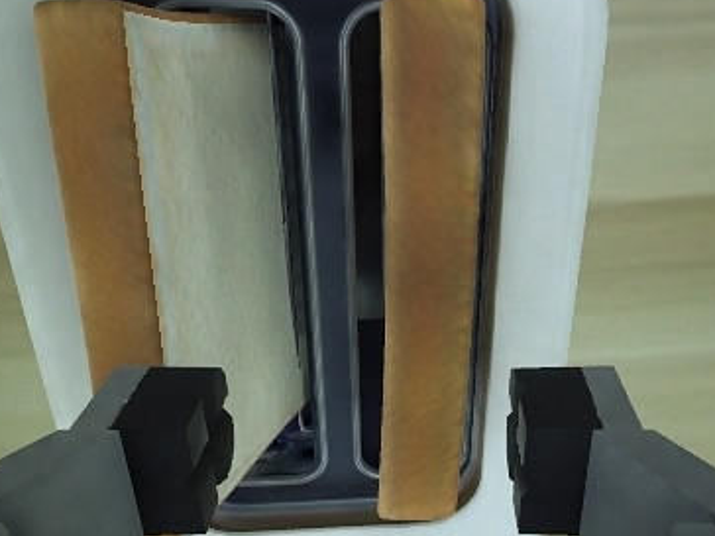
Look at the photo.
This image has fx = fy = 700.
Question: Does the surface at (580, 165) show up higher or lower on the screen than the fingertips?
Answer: Higher.

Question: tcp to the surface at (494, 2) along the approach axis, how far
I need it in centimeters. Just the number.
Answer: 7.4

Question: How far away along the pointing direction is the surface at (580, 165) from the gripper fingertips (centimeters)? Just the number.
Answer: 6.6

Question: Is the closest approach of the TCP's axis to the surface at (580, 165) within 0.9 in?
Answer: No.

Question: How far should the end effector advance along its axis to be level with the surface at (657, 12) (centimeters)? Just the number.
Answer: 22.8

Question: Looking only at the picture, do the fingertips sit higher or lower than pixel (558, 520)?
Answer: Higher.

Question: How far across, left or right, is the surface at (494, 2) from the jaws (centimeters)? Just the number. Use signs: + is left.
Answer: -2.3

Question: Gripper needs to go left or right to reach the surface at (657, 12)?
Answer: right

